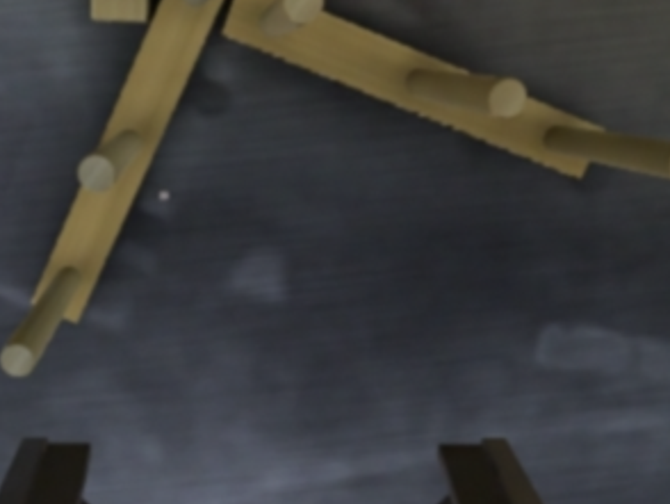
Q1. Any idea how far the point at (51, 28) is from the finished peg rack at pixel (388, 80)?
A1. 11.7 cm

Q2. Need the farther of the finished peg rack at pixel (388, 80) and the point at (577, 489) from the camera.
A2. the point at (577, 489)

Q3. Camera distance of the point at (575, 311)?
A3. 33.7 cm

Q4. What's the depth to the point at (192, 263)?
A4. 31.0 cm

